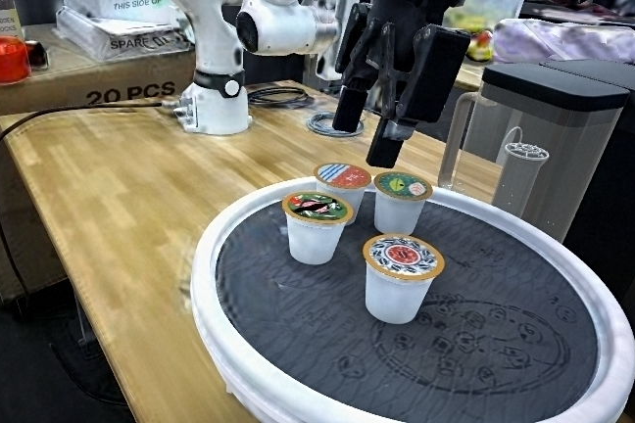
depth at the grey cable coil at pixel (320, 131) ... 1.152 m.
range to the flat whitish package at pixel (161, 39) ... 1.442 m.
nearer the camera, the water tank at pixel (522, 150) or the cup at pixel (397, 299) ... The cup.
